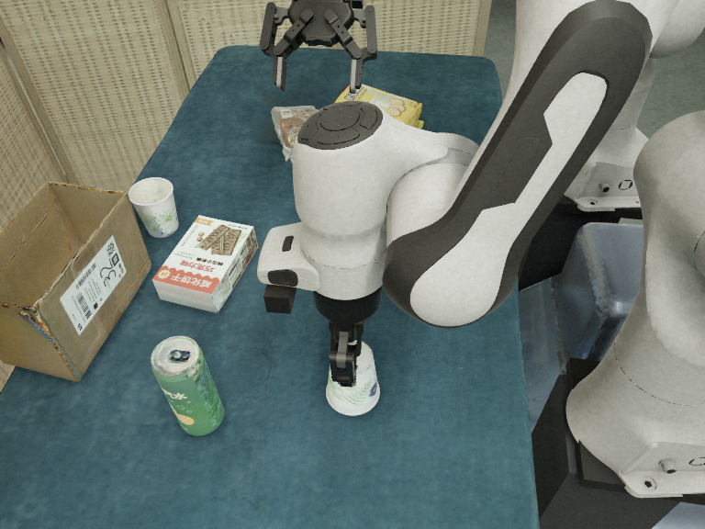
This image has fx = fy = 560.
* **the brown cardboard box near (81, 281) depth (from camera) (cm):** 74.0
* **sensor-to-green drink can near (175, 379) distance (cm):** 61.3
* **distance from camera to pixel (599, 283) (cm):** 85.1
* **Euclidean distance the brown cardboard box near (81, 281) to the green drink can near (175, 379) (cm):** 23.3
